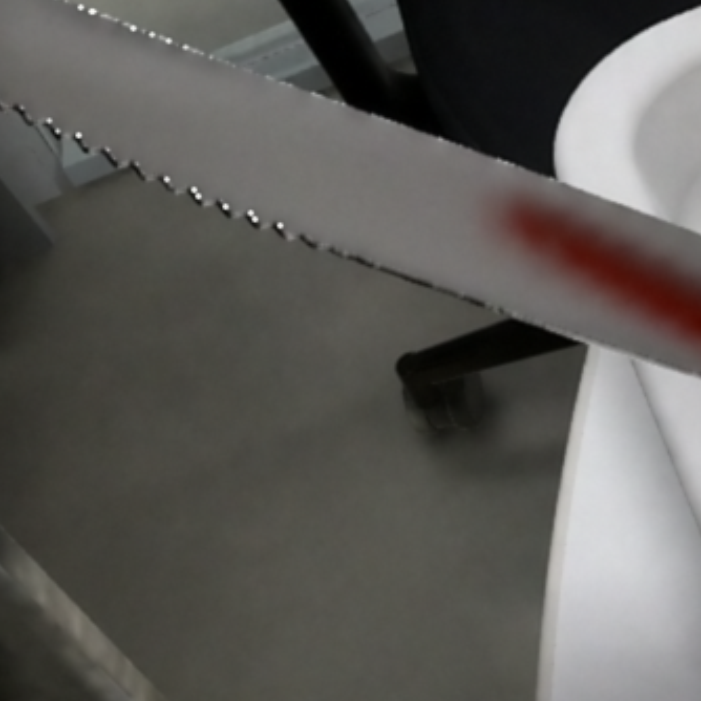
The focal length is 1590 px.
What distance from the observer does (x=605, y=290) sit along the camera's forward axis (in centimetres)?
15.8

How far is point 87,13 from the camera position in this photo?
146mm

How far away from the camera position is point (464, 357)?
3.902 feet

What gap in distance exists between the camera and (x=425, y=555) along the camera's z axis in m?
1.210

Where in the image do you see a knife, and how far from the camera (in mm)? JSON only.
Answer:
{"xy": [542, 231], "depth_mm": 158}

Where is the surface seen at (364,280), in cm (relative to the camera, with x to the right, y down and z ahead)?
(1.2, -6.3, 142.7)

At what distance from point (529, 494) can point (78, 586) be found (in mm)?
383

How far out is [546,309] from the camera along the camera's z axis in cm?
15.5

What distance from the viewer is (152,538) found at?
1.322 metres

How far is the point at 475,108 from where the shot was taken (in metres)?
0.780

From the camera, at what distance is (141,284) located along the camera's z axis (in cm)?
154.2

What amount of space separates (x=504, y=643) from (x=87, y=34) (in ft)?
3.367

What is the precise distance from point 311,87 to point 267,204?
1.503m

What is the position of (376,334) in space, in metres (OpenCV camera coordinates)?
(0.022, -0.014, 1.377)

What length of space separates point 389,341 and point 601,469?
1090 millimetres
